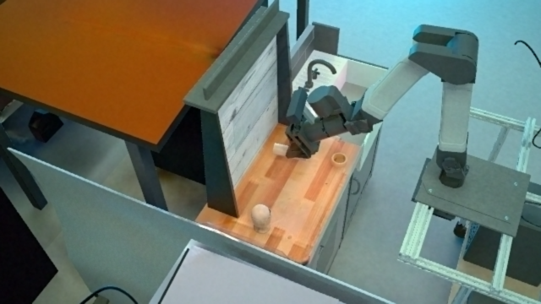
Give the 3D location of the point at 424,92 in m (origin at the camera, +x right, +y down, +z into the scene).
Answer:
(0.694, -0.268, 2.326)

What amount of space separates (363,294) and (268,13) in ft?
2.051

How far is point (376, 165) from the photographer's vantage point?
2053mm

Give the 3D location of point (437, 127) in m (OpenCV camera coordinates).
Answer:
(0.704, -0.102, 2.181)

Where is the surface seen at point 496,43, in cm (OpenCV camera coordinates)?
(111.3, -53.5, 254.5)

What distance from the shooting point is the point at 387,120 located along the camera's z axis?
2.216 metres

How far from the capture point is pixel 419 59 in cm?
96.6

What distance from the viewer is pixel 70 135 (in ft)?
7.215

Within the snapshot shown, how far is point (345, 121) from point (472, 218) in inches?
14.20

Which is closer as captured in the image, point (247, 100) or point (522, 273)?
point (247, 100)

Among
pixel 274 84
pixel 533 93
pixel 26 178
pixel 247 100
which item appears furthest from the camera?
pixel 533 93

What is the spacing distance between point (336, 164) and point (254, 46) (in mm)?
406

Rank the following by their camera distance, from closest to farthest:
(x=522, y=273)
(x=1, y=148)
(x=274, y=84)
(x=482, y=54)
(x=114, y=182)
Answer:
(x=274, y=84), (x=522, y=273), (x=1, y=148), (x=114, y=182), (x=482, y=54)

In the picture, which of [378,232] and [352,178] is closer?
[352,178]

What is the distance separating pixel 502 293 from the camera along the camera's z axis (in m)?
1.080

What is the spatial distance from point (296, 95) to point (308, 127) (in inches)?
3.32

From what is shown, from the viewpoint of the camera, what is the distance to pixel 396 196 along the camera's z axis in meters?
1.954

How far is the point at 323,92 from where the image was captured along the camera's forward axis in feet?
3.804

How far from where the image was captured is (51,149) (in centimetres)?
214.7

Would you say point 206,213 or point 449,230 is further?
point 449,230

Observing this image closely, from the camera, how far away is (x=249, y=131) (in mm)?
1285

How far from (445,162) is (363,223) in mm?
767

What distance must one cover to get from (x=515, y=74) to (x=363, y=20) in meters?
0.784
